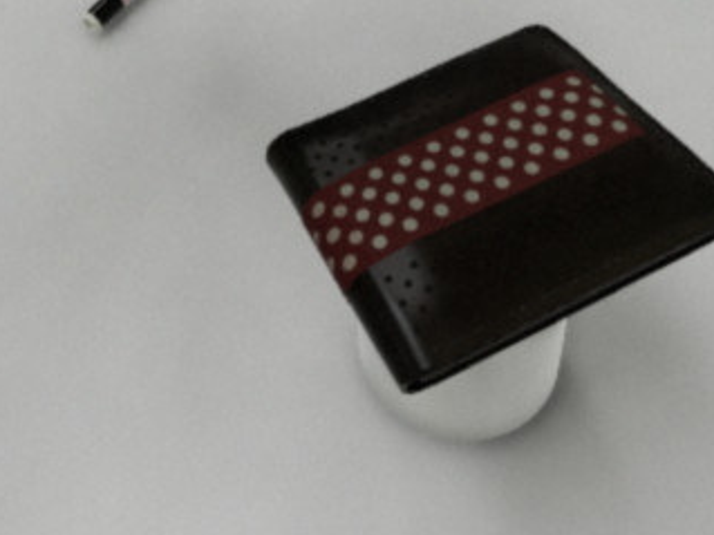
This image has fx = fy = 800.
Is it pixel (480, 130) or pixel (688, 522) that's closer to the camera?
pixel (480, 130)

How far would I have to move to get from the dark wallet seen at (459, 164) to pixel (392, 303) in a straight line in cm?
4.8 cm

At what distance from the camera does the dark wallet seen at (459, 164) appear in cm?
24.5 cm

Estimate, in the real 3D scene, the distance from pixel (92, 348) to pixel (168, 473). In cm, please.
7.3 cm

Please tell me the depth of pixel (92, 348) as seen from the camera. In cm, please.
38.9 cm

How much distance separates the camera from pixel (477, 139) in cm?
24.9 cm

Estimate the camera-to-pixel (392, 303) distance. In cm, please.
22.7 cm

